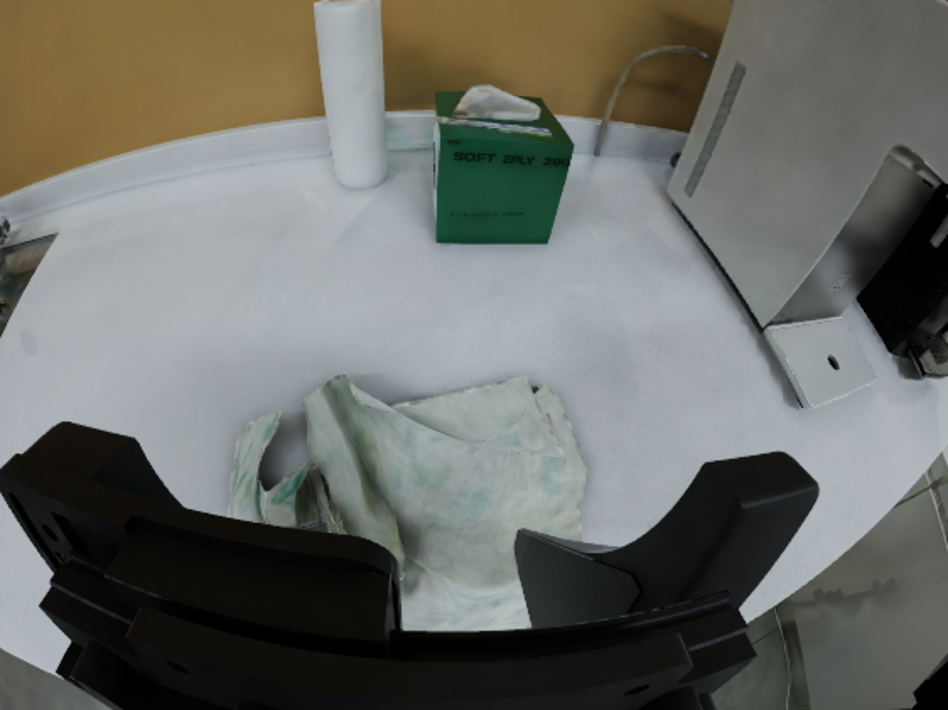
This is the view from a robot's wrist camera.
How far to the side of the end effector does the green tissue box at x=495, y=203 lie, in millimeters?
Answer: Right by 59 millimeters
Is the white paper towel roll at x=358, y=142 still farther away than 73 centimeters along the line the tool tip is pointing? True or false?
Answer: False
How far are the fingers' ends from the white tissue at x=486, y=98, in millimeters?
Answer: 332 millimeters
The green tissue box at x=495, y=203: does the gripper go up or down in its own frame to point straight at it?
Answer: Up
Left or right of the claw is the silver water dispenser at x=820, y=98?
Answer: Right
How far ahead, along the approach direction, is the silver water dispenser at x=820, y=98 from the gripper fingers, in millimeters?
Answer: 160 millimeters
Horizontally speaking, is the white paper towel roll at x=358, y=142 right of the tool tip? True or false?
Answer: False
